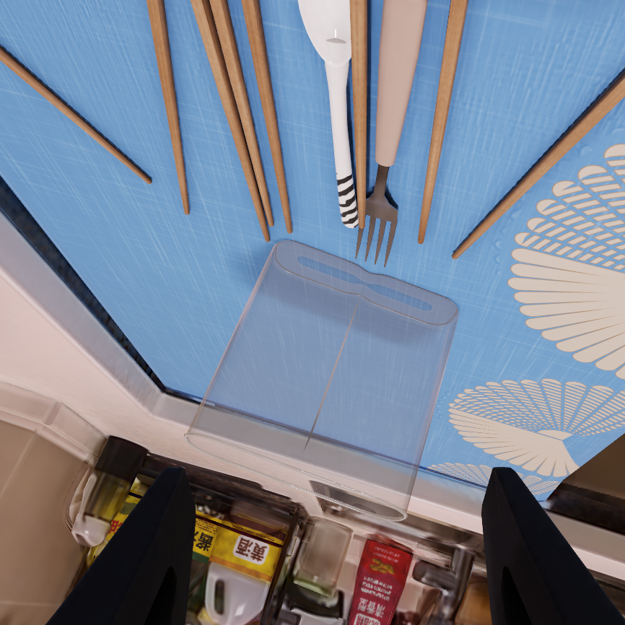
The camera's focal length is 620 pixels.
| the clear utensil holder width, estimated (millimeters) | 136 |
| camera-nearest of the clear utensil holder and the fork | fork |
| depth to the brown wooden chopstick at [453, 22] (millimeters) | 232 |
